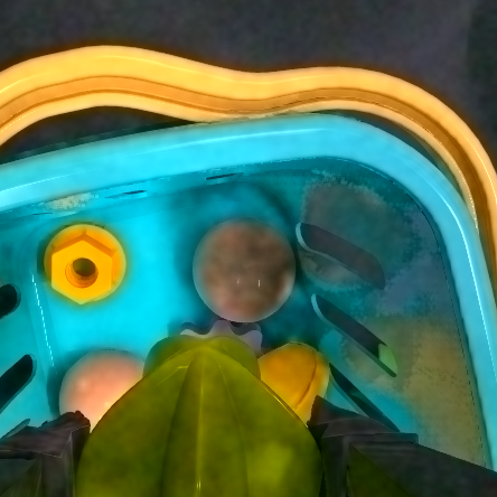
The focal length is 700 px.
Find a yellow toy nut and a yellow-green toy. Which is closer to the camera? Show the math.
Yellow toy nut: pixel (69, 287), depth ≈ 28.4 cm
Yellow-green toy: pixel (187, 486), depth ≈ 11.6 cm
Depths: 11.6 < 28.4
Answer: yellow-green toy
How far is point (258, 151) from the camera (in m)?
0.159
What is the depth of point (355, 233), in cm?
22.0
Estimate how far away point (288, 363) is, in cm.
27.0
